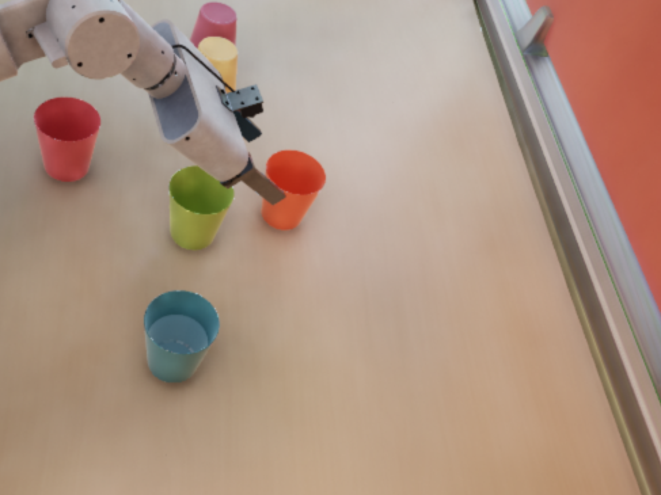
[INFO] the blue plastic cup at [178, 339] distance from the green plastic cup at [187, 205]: 20.9 cm
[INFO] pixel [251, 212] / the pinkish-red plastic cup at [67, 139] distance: 25.0 cm
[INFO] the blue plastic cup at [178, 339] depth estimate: 79.6 cm
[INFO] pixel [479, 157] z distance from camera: 118.6 cm
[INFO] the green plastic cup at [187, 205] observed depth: 94.2 cm
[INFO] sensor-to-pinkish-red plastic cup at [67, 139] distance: 95.4 cm
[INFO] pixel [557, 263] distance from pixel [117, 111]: 64.3 cm
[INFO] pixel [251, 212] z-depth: 99.2 cm
